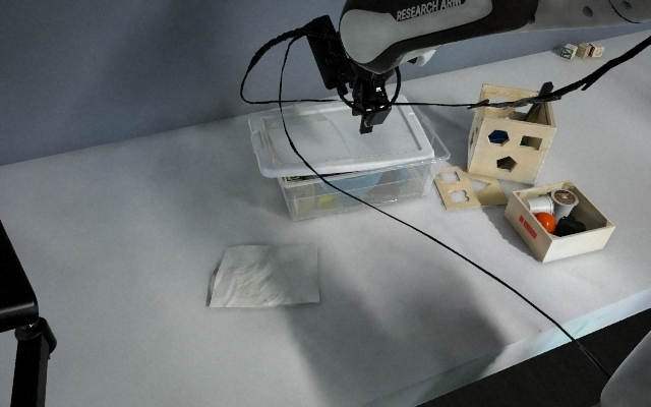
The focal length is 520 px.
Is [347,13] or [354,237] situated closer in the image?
[347,13]

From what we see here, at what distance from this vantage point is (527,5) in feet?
1.493

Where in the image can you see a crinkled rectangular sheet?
[257, 266]

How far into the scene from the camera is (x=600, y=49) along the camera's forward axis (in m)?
1.500

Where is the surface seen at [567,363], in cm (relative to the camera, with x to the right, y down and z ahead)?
(91.2, 60.5, 197.8)

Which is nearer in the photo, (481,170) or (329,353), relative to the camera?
(329,353)

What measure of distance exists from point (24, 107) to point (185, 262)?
479 millimetres

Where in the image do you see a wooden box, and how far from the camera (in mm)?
[549,249], 923 mm

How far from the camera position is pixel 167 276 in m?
0.910

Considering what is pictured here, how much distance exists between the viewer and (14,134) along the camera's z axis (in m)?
1.082

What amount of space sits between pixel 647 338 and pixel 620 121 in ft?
3.103

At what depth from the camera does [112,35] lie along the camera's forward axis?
3.377 feet

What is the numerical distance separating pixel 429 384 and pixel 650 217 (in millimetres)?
596

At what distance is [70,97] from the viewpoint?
3.533ft

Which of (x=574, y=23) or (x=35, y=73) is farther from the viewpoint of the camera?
(x=35, y=73)

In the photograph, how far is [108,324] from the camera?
0.838 metres

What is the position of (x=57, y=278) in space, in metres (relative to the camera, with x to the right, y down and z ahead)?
(-0.461, 0.129, 0.902)

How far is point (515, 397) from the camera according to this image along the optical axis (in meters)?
1.878

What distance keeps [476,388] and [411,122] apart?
49.09 inches
